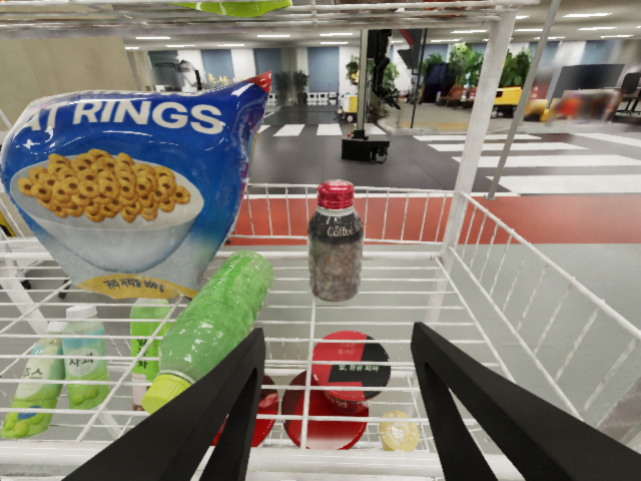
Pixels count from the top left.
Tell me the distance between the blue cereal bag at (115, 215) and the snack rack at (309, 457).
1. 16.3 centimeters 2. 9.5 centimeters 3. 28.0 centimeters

3.

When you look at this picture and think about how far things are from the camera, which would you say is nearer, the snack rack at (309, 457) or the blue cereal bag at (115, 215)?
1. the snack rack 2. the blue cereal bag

1.

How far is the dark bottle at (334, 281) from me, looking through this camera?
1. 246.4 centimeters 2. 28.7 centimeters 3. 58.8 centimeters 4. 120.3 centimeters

2.

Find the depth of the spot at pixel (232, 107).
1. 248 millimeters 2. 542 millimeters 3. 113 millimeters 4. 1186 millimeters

1.

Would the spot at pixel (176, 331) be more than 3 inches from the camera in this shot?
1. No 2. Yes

2.

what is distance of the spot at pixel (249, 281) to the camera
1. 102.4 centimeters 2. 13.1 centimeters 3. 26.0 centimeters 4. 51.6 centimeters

3.

